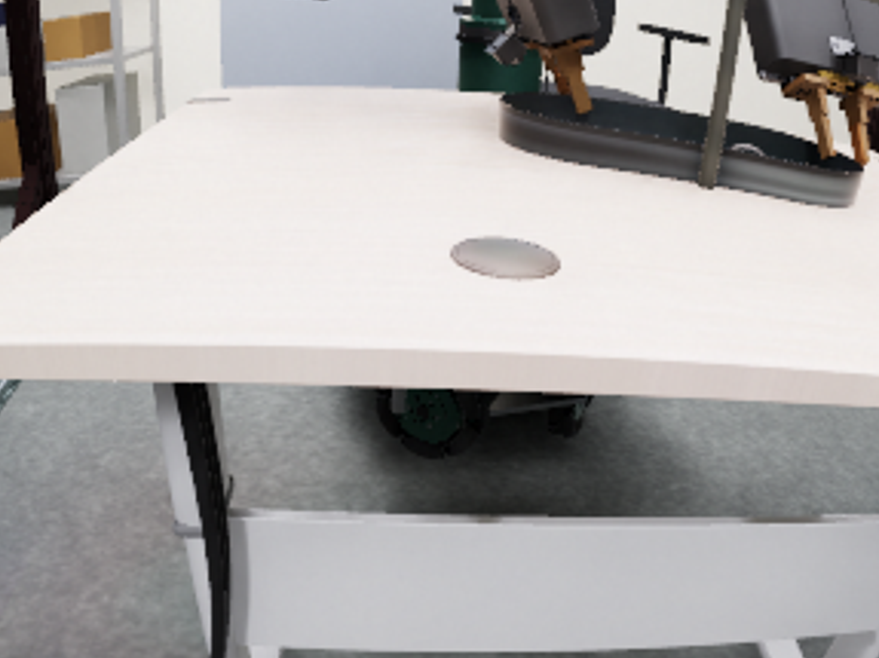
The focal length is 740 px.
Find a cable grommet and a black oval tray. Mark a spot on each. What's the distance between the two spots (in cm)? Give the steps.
Cable grommet: at (516, 267), depth: about 30.8 cm
Black oval tray: at (620, 139), depth: about 46.1 cm
Difference across the image: about 16.5 cm
Depth difference = 46.1 - 30.8 = 15.3 cm
Total distance = sqrt(difference across the image^2 + depth difference^2) = sqrt(16.5^2 + 15.3^2) = 22.5 cm
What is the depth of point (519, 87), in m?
1.008
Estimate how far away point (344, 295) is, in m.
0.283
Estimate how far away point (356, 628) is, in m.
0.636
